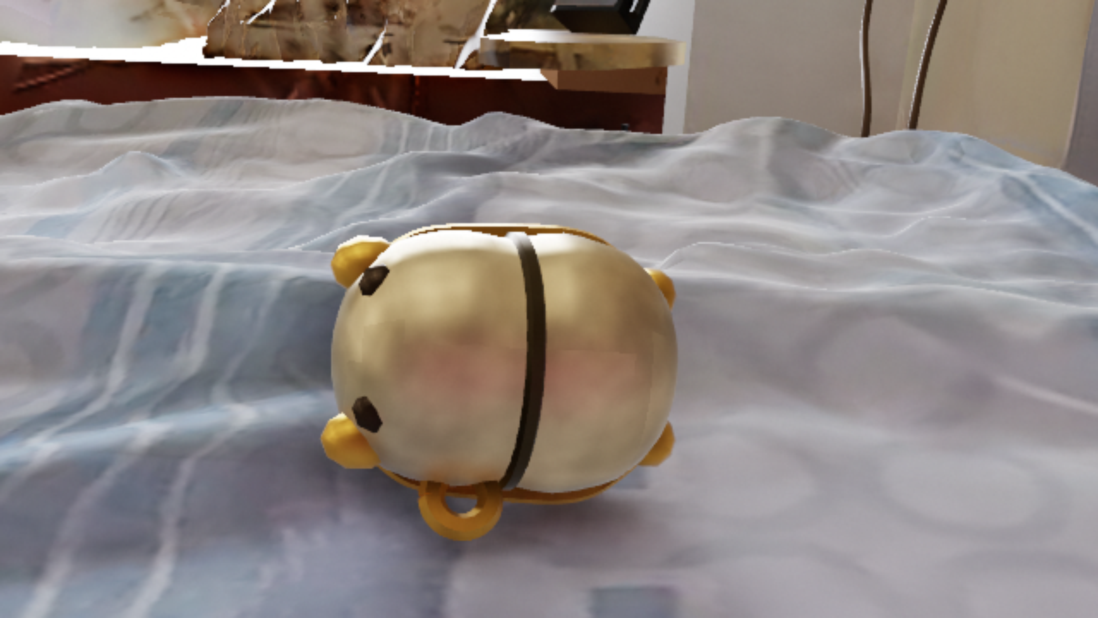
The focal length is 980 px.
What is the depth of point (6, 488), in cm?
12.4
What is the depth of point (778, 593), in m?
0.118
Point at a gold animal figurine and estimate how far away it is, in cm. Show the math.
Pixel: (440, 357)
Endpoints: (332, 381), (677, 381)
Apparent span = 677 − 332 = 345 px
Physical span ≈ 4.2 cm
Depth = focal length × physical span ÷ apparent span = 980 × 4.2 ÷ 345 = 11.9 cm
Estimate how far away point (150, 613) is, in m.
0.112
